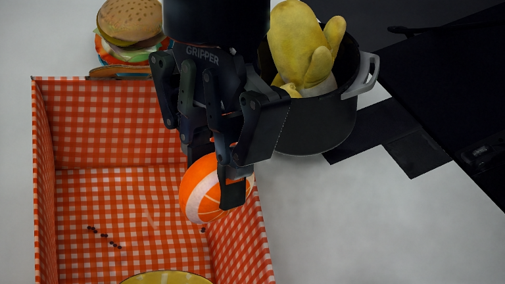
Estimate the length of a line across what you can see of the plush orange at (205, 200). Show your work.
True size ~ 4.5 cm
Edge pixels: (192, 165), (214, 221)
Size in pixels = sqrt((214 - 192)**2 + (221 - 165)**2) = 60 px
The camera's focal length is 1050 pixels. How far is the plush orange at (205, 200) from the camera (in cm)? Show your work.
Depth = focal length * true size / size in pixels = 1050 * 4.5 / 60 = 78.8 cm
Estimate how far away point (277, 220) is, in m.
0.95
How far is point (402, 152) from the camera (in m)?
1.02
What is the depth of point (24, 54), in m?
1.10
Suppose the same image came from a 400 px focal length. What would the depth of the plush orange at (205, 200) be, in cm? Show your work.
Depth = focal length * true size / size in pixels = 400 * 4.5 / 60 = 30.0 cm
